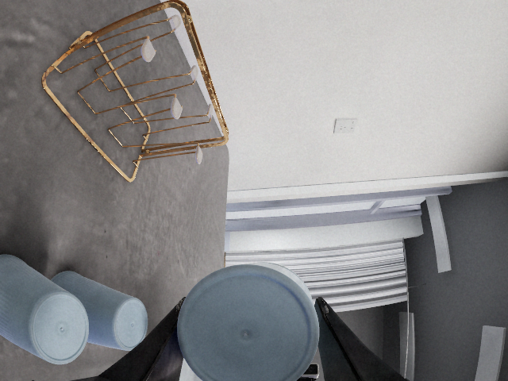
Shift needed to aim at the gold wire cup holder at (174, 21), excluding any forward motion?
Left by 9.8cm / up by 20.0cm
What distance along the pointing axis separates the jaws from the gold wire cup holder at (174, 21)?
About 21.7cm
how far do my fingers have to go to hit the surface at (24, 205), each way
Left by 24.0cm / up by 1.8cm / forward by 6.9cm
Quick one: gripper-relative move to the surface at (128, 314), all three components?
Left by 12.1cm / down by 8.7cm / forward by 4.8cm
Is the surface at (133, 247) on the gripper's right or left side?
Left
How far should I advance the hand so its fingertips are level with the surface at (133, 247)?
About 21.8cm
